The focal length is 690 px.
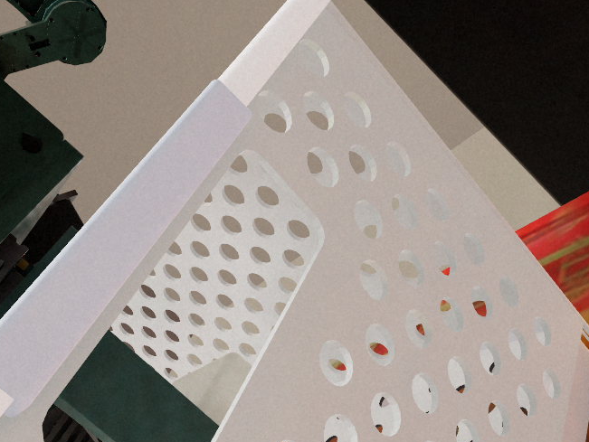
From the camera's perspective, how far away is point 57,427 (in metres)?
0.222

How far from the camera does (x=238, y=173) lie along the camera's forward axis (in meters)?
0.229

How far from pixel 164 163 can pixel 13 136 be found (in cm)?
6.1

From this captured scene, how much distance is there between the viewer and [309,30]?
0.159m

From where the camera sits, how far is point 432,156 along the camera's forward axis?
0.176 meters

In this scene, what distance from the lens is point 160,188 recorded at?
105mm

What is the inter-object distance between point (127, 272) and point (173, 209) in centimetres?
1.4

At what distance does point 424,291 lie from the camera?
0.153 m

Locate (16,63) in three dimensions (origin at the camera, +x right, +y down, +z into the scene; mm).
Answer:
(-288, -162, 713)

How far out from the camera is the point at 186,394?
0.228 meters

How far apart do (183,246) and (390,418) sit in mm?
99

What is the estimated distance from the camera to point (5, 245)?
0.140 meters

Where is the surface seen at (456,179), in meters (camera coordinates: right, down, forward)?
(0.040, -0.010, 0.179)

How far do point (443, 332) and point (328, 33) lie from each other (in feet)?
0.235

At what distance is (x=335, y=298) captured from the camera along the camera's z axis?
13.2 centimetres

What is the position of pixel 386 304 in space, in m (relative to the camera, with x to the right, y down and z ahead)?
(0.018, 0.017, 0.142)
